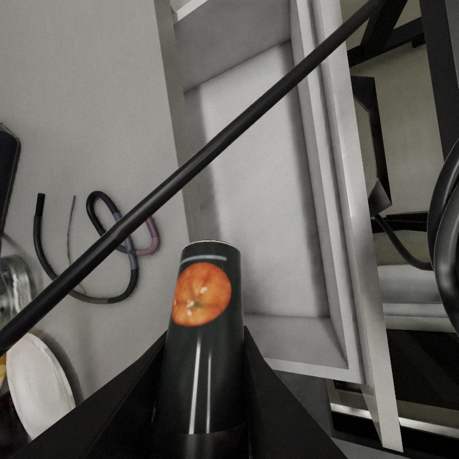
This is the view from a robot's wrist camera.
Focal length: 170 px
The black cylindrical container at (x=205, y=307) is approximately 3.7 cm in width.
